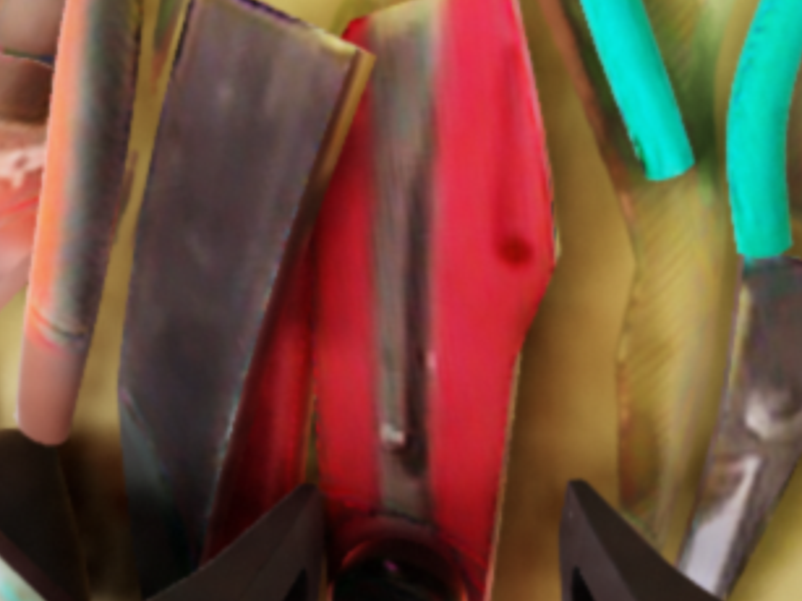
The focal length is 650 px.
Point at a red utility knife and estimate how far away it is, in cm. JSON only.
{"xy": [393, 455], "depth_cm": 10.5}
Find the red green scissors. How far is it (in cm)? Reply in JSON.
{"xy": [758, 458], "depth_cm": 9.9}
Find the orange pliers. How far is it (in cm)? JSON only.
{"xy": [64, 152], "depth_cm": 8.0}
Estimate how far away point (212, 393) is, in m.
0.095
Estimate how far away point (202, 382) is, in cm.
9.5
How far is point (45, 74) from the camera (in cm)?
9.5
